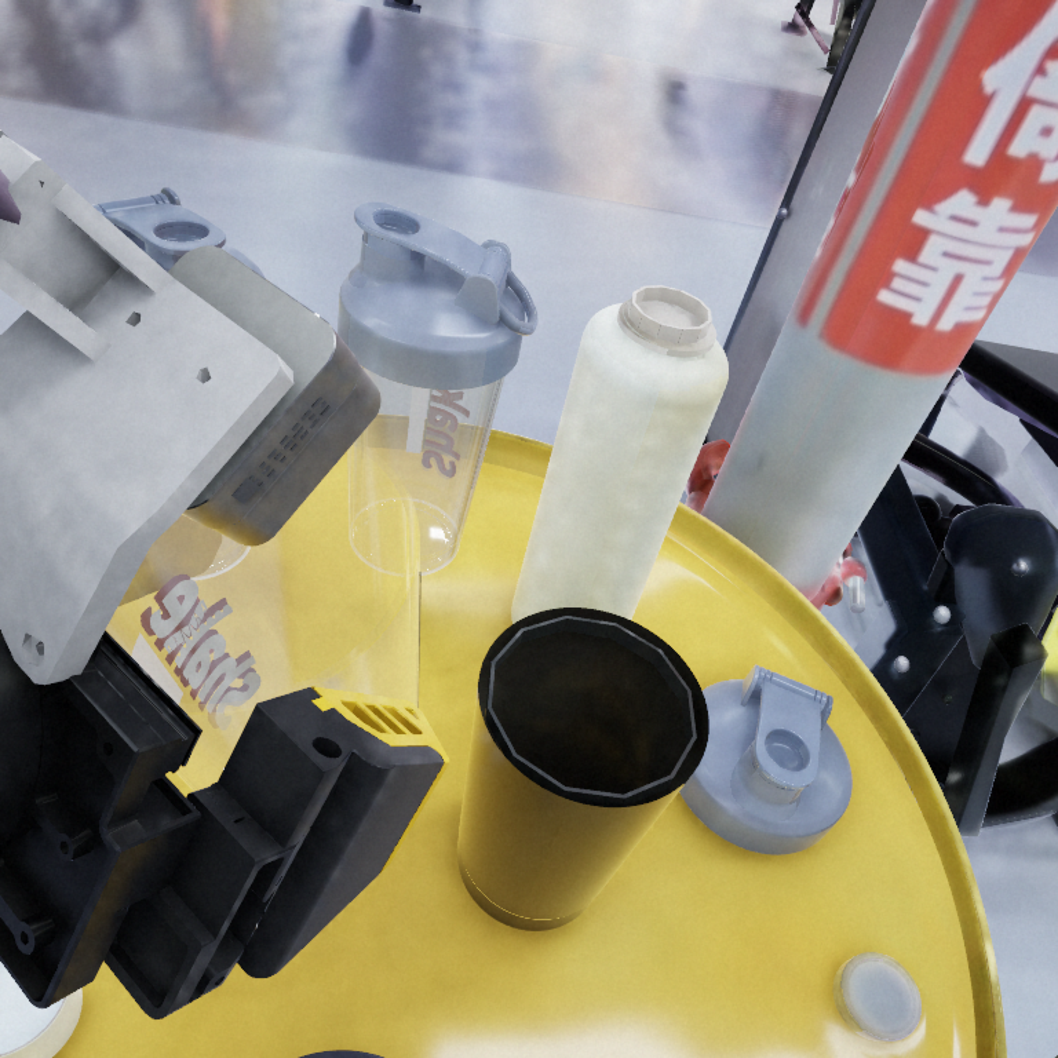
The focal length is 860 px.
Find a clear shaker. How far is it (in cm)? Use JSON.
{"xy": [397, 295], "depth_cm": 40.3}
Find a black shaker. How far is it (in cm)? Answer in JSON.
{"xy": [590, 740], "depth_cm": 40.0}
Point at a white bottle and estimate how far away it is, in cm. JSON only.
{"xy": [667, 351], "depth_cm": 36.1}
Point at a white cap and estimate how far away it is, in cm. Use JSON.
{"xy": [880, 982], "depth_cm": 38.5}
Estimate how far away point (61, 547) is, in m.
0.141
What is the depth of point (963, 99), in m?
0.436
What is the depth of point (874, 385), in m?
0.537
